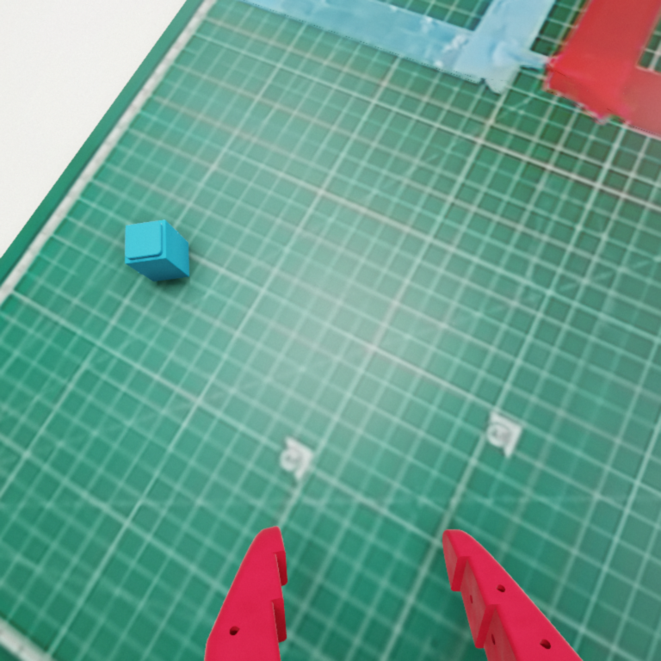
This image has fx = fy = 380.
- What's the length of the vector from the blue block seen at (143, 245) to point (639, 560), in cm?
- Around 20.0 cm.
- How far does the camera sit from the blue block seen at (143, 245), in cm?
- Close to 13.8 cm.
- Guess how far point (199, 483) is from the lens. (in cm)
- Depth: 14.0 cm.
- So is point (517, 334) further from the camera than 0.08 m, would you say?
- yes
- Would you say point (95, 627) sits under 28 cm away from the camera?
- yes
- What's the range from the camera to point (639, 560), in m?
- Depth: 0.123 m.
